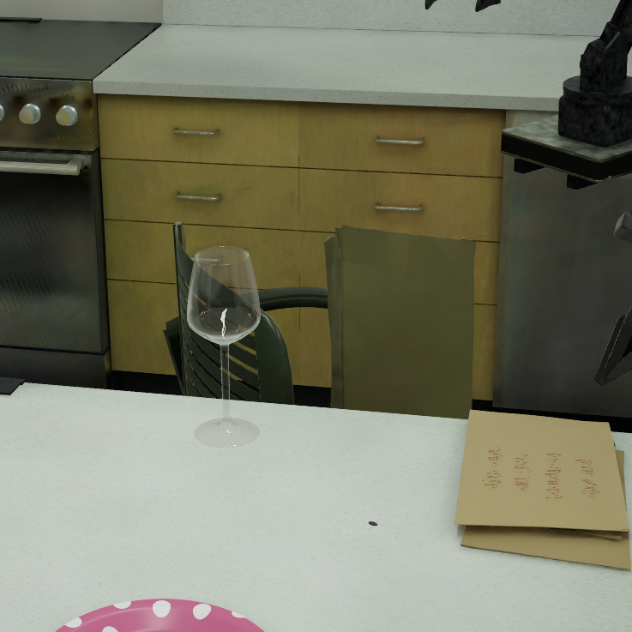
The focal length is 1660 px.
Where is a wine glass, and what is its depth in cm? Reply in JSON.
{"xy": [234, 285], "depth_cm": 185.5}
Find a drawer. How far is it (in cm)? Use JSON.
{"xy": [252, 195], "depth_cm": 385.0}
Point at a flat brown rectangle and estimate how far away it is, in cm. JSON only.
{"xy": [518, 473], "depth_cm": 181.1}
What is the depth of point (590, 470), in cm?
181.8
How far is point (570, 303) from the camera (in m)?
3.737
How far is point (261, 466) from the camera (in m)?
1.882
